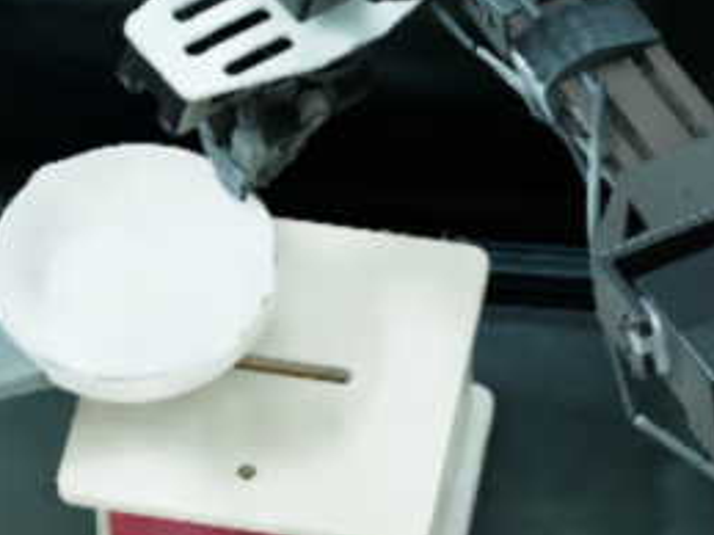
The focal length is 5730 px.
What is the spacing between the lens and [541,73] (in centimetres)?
197.3

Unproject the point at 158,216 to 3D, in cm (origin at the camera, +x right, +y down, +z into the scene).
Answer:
(-8.0, -2.1, 230.6)

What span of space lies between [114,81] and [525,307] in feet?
0.672

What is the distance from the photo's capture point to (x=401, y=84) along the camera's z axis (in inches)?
93.62

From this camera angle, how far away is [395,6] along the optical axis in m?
2.201

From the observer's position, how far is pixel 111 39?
2.373 meters

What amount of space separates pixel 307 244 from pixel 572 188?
0.476ft

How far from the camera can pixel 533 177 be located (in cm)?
242.0

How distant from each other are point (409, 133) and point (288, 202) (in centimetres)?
7.9

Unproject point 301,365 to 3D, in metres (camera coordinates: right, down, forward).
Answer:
(-0.022, 0.039, 2.299)

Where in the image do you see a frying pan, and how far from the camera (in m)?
(92, 296), 2.285 m

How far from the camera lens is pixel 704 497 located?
238.8 centimetres

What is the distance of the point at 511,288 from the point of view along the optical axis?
2439mm

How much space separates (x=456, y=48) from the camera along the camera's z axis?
7.728ft
